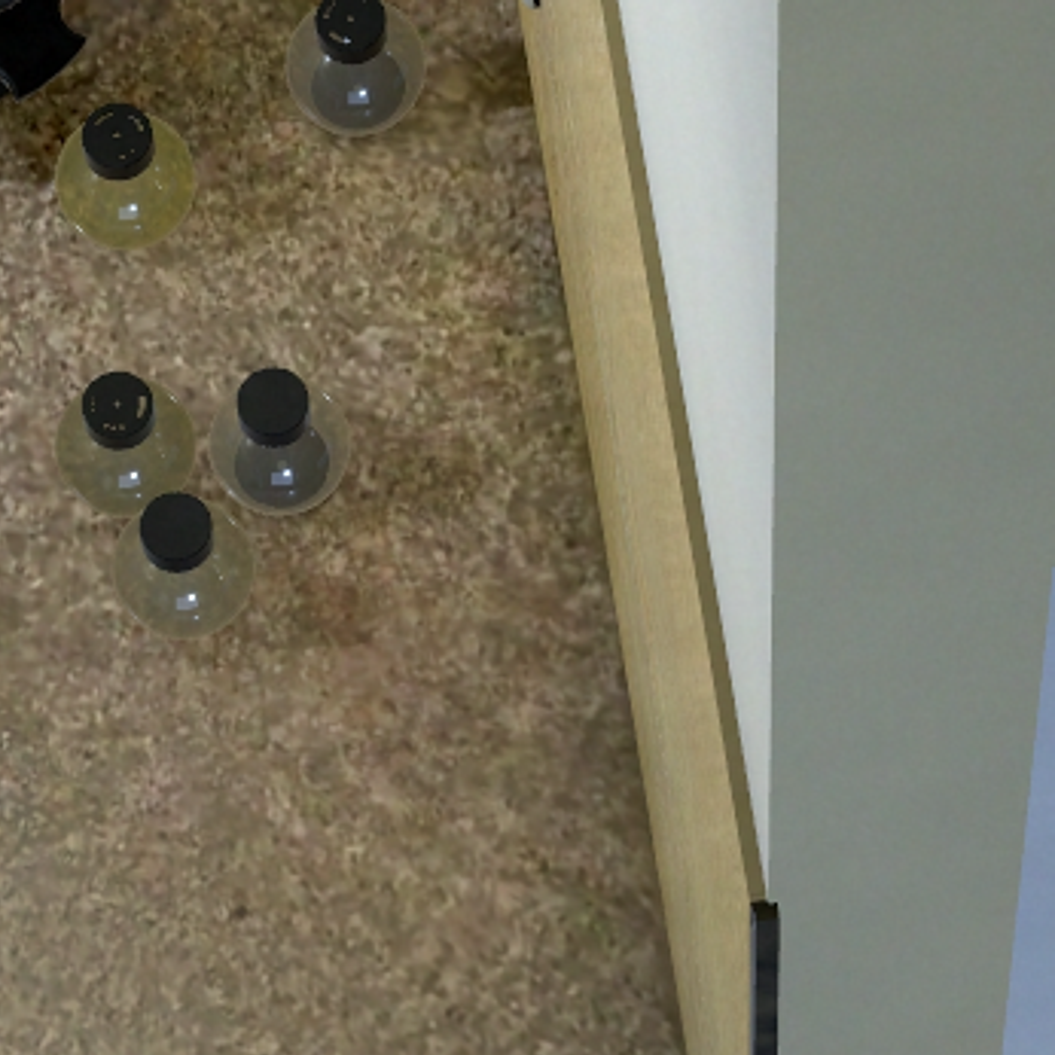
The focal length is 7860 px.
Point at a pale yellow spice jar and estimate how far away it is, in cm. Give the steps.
Pixel: (153, 196)
Opposite edges: (54, 181), (194, 181)
Size in the image = 194 − 54 = 140 px
Actual size ≈ 8.1 cm
Depth = focal length × actual size ÷ size in the image = 7860 × 8.1 ÷ 140 = 454.8 cm
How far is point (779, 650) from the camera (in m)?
3.159
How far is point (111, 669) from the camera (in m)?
4.494
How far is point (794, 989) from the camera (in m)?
3.579
